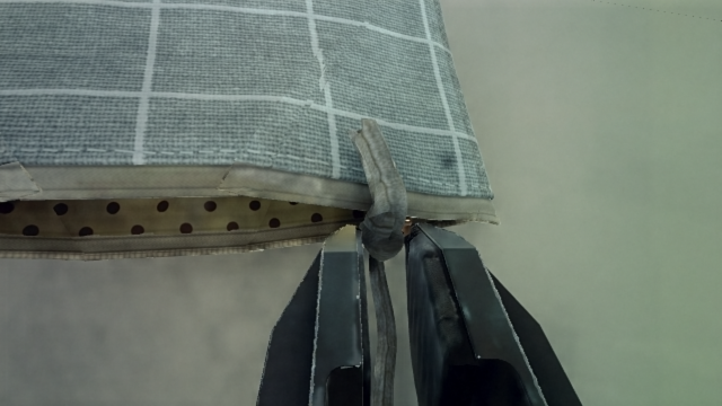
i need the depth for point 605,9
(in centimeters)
21.5 cm

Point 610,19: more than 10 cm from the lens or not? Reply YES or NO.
YES

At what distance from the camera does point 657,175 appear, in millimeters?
169 mm

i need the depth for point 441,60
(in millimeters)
133 mm

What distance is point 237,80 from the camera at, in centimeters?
10.2 cm

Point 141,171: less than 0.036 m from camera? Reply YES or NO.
NO

